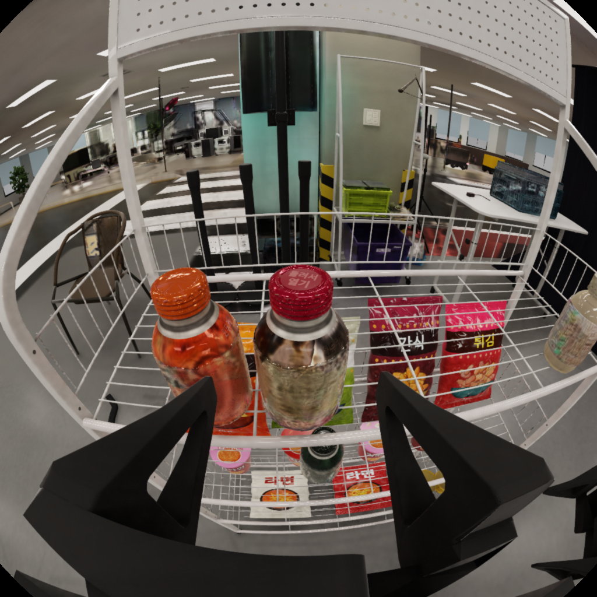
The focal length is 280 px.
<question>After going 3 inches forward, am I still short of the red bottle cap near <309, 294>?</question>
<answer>Nope</answer>
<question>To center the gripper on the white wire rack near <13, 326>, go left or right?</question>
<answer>Left, I think.</answer>
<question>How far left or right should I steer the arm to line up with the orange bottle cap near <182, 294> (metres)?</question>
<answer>Maybe 0.065 metres left.</answer>
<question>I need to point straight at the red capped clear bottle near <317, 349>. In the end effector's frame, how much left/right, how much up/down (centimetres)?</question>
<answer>It's 1.2 centimetres right and 1.4 centimetres down.</answer>
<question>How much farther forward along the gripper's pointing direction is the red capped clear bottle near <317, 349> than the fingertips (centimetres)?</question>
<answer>4.5 centimetres more.</answer>
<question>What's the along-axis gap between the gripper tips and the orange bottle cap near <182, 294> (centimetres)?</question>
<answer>5.0 centimetres or so.</answer>
